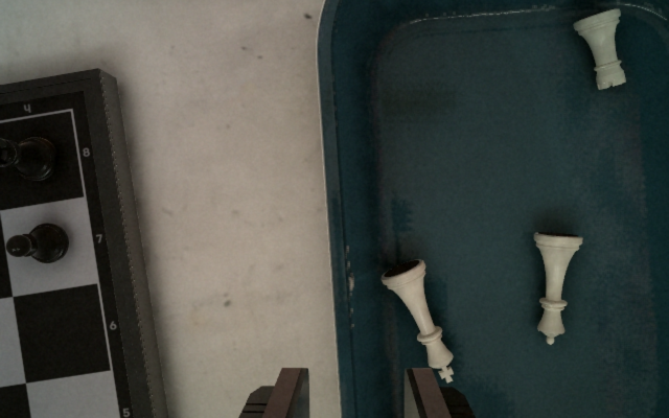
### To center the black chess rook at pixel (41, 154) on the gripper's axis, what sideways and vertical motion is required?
The sideways and vertical offset from the gripper's axis to the black chess rook at pixel (41, 154) is 12.3 cm left and 6.6 cm up.

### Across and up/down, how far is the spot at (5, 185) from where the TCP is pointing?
Move 14.3 cm left and 5.3 cm up.

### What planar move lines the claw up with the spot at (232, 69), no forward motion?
The offset is 5.4 cm left and 10.2 cm up.

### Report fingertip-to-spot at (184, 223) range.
Something like 13.1 cm.

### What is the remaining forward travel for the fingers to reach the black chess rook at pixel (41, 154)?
Still 7.9 cm.

